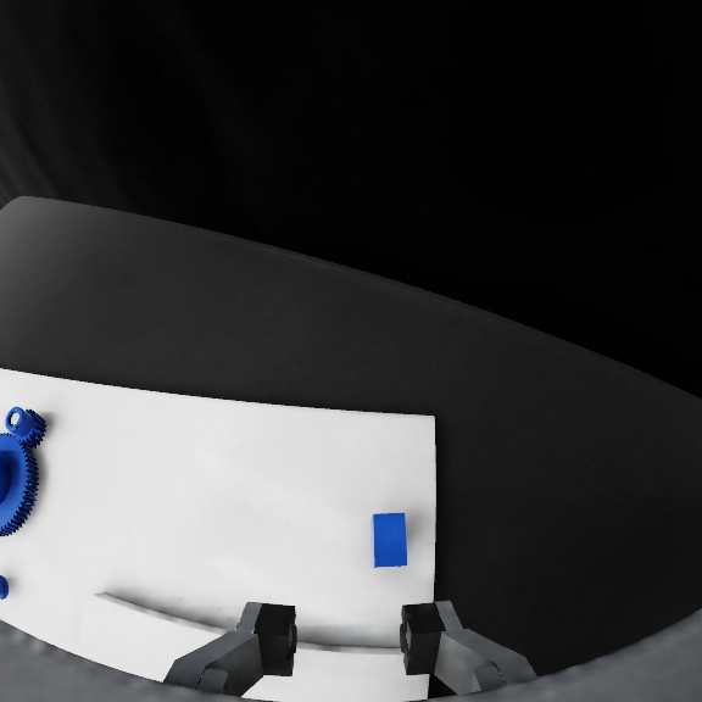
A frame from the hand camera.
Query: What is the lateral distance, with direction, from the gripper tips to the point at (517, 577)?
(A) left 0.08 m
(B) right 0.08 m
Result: B
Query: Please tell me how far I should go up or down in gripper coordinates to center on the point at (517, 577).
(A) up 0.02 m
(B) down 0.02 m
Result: B
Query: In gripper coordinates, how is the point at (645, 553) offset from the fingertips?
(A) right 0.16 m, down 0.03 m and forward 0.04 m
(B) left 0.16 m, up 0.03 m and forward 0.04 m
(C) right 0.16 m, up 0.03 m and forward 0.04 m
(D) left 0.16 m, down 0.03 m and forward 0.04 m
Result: A
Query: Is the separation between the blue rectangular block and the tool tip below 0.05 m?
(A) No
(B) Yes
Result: B
